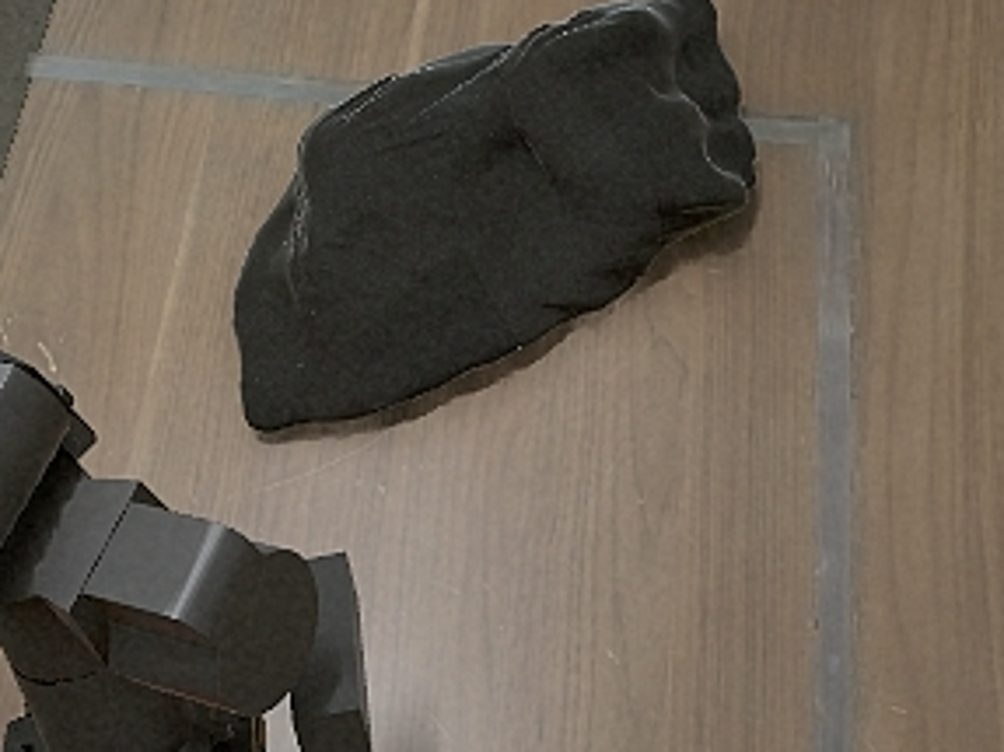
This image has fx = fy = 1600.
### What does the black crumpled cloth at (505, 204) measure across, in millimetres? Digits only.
159

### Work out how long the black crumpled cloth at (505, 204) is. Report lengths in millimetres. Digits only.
288

